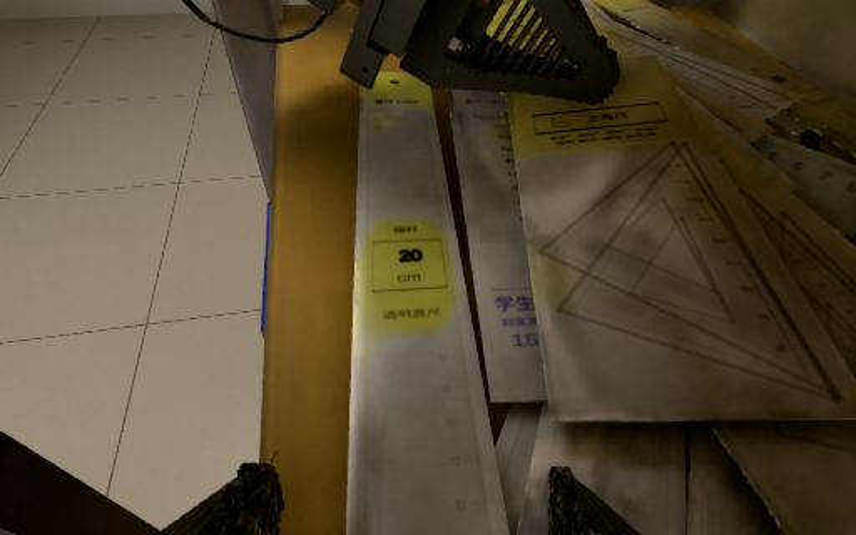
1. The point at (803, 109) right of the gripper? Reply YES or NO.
YES.
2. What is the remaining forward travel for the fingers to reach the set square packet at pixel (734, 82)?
About 16.7cm along the axis.
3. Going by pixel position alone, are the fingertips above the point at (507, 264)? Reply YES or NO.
NO.
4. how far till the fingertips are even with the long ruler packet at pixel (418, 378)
4.2cm.
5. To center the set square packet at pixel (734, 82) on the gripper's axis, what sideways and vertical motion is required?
Needs 14.5cm to the right and 8.1cm up to point at the set square packet at pixel (734, 82).
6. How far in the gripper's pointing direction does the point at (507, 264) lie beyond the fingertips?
It's 8.1cm.
